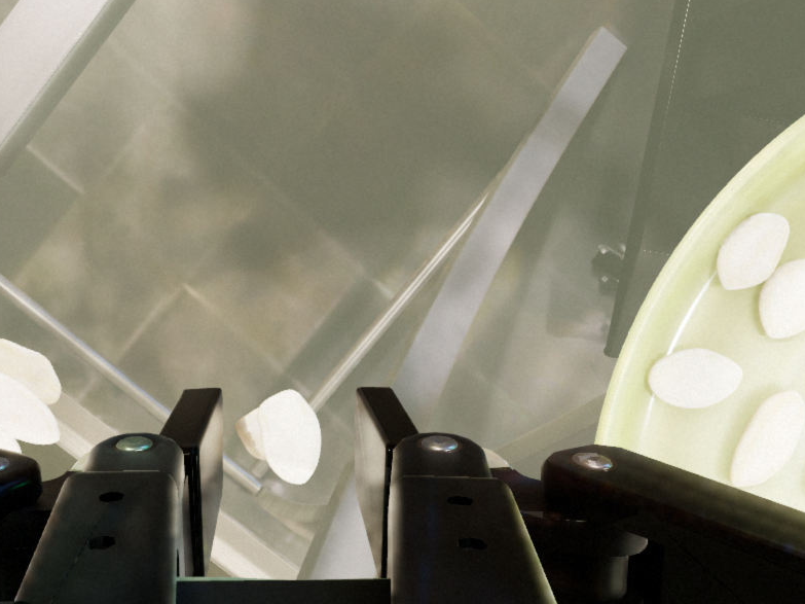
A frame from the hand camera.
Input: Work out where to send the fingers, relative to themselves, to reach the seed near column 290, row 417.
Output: Right: 0 mm, then up: 2 mm, then forward: 5 mm
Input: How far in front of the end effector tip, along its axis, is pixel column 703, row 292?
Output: 8 mm
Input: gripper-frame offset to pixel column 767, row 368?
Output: Right: 97 mm, then up: 12 mm, then forward: 8 mm
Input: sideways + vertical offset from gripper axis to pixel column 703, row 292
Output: Right: 83 mm, then up: 27 mm
